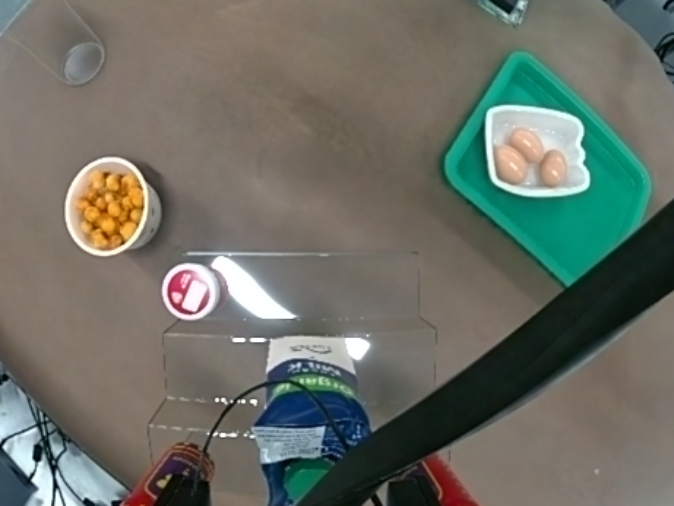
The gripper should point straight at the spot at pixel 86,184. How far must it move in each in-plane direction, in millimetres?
Jog 272 millimetres to the left and 185 millimetres up.
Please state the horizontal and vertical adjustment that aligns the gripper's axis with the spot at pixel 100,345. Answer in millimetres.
The alignment correction needed for the spot at pixel 100,345 in the gripper's own frame is 276 millimetres to the left and 27 millimetres down.
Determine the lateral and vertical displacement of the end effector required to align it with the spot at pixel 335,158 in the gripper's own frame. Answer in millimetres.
The sideways and vertical offset from the gripper's axis to the spot at pixel 335,158 is 41 millimetres to the right and 226 millimetres up.
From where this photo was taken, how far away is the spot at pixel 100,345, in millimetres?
Looks like 459 millimetres.
